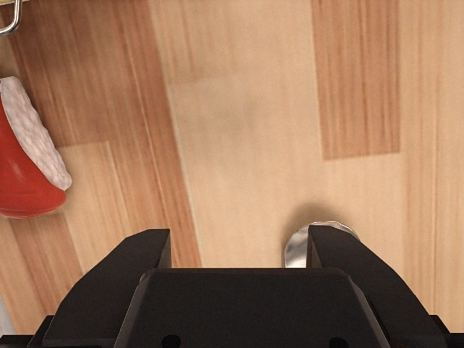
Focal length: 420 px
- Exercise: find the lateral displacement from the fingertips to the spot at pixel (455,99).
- 8.3 cm right
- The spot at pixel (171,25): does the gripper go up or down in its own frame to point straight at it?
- up
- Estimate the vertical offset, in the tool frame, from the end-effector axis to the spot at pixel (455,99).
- 4.0 cm up
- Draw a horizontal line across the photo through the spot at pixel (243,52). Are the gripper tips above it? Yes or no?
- no
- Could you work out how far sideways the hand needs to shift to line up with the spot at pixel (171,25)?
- 2.5 cm left
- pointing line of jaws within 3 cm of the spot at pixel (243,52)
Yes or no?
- no
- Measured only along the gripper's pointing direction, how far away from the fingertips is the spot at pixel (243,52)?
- 5.8 cm
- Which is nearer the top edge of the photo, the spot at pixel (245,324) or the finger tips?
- the finger tips
